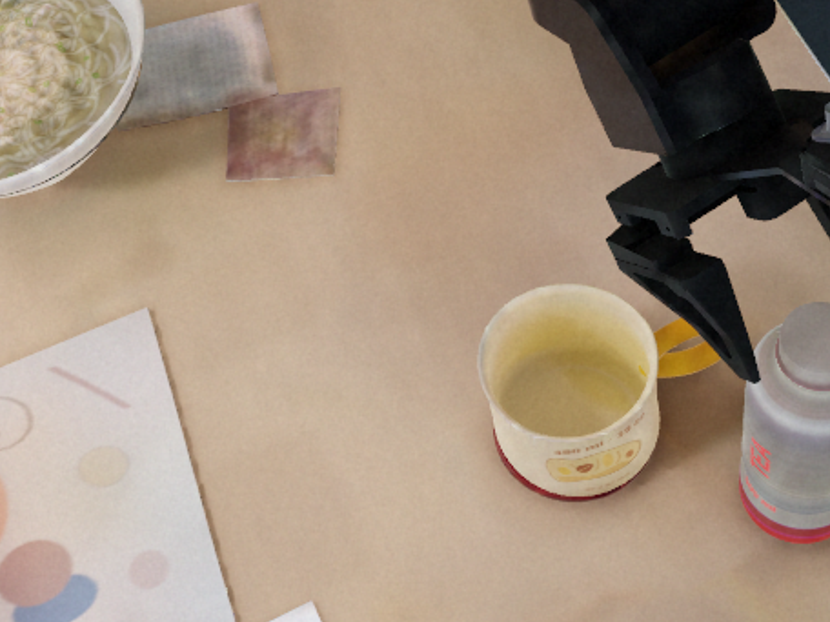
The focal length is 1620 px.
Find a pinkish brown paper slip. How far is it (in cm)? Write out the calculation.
Location: (293, 128)
Edges: (227, 137), (336, 131)
Size in pixels = sqrt((336 - 227)^2 + (137 - 131)^2) = 109 px
Physical size ≈ 7.5 cm
Depth = focal length * physical size / size in pixels = 1620 * 7.5 / 109 = 111.5 cm
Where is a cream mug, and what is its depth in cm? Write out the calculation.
Location: (566, 401)
Edges: (492, 318), (656, 436)
Size in pixels = sqrt((656 - 492)^2 + (436 - 318)^2) = 202 px
Physical size ≈ 11.4 cm
Depth = focal length * physical size / size in pixels = 1620 * 11.4 / 202 = 91.4 cm
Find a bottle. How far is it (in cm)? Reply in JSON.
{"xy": [785, 421], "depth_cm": 76.2}
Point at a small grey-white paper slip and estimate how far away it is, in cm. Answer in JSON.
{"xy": [228, 59], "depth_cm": 113.7}
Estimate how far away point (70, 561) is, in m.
0.948
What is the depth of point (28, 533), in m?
0.963
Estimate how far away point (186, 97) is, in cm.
112.5
